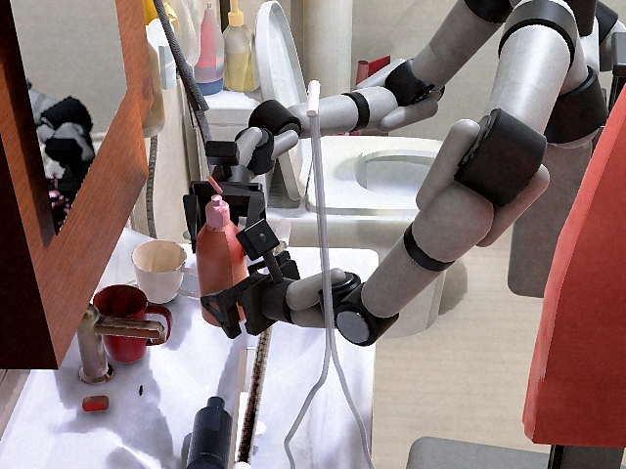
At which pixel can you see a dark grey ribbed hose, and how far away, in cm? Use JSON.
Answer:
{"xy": [177, 54], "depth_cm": 153.7}

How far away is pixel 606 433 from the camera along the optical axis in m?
1.058

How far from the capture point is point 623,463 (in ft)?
7.780

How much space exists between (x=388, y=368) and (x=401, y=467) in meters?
0.336

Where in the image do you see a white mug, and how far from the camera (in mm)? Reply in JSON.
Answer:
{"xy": [148, 259], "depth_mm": 1640}

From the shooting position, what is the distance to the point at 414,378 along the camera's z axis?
2617mm

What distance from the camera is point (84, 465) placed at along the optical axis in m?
1.351

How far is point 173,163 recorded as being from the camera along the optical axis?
7.549ft

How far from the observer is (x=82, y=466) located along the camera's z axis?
1350 mm

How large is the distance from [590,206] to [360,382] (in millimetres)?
606

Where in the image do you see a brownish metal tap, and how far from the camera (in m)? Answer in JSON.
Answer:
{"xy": [89, 325], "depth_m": 1.419}

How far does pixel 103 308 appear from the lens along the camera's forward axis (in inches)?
59.22

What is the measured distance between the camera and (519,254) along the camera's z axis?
150.8 cm

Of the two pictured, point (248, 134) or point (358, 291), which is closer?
point (358, 291)

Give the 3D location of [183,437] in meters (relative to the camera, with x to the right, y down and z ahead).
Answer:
(-0.197, 0.309, 1.546)

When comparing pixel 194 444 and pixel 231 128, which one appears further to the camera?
pixel 231 128

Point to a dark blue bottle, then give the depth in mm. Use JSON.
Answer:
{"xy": [206, 421], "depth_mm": 1501}

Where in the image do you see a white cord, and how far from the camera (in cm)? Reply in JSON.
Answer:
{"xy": [333, 345], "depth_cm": 106.1}

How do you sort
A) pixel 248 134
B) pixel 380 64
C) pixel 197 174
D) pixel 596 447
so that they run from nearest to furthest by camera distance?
pixel 248 134
pixel 596 447
pixel 197 174
pixel 380 64

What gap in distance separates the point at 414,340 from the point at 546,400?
1.701m

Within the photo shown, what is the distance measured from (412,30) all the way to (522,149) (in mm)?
1898

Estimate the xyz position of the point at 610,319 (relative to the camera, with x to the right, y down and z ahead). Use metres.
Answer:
(0.287, 0.082, 0.977)
